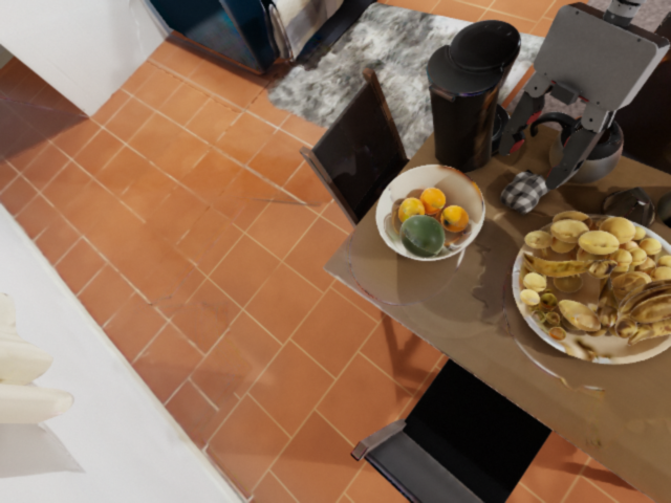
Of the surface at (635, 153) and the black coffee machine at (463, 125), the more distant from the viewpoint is the surface at (635, 153).
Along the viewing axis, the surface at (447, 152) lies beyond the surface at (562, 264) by 20.0 cm.
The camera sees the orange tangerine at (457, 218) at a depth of 95.4 cm.
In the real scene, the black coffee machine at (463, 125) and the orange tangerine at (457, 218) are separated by 20.8 cm, point to point.
